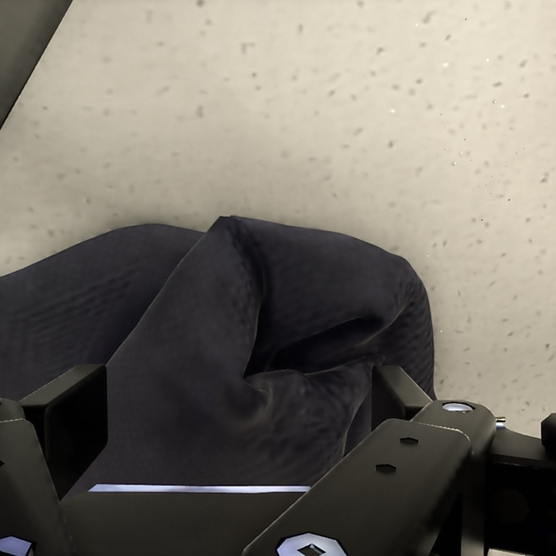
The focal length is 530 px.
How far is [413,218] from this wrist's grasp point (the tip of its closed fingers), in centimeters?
11.8

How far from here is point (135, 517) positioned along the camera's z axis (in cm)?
6.1

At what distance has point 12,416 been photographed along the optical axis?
8.6 centimetres

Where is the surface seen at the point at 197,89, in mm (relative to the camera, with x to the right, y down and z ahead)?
(-31, -72, 202)

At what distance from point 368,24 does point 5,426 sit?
181 mm

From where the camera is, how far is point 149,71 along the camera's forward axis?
0.199 metres

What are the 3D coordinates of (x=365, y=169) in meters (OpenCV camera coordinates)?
(0.036, -0.044, 0.214)

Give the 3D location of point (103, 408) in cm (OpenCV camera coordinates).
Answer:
(-4.4, 3.3, 13.3)

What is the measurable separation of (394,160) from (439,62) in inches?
1.54

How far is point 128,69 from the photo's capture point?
0.199m

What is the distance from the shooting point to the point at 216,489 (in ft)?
0.224

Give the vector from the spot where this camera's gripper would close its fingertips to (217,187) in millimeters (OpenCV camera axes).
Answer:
(-15, -69, 72)

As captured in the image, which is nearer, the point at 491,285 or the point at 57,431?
the point at 57,431

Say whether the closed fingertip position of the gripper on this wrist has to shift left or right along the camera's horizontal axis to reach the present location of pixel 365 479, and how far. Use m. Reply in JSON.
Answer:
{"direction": "right", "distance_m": 0.019}

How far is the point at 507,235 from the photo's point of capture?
0.225 m

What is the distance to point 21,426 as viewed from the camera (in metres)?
0.070

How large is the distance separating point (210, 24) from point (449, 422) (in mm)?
168

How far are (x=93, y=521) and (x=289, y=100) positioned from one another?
17.5 cm

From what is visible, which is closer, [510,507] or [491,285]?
[510,507]

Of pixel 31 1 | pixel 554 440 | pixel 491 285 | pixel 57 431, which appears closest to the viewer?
pixel 554 440

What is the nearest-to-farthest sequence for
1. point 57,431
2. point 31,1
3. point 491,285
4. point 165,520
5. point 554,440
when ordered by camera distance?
point 165,520, point 554,440, point 57,431, point 31,1, point 491,285

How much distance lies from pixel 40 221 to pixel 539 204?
20.9 centimetres

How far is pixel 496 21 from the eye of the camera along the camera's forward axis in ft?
0.634

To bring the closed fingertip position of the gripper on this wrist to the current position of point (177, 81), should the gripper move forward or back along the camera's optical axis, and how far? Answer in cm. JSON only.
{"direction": "forward", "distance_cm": 5.7}

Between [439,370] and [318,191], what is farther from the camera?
[439,370]

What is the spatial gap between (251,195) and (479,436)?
156mm

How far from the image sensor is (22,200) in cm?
21.7
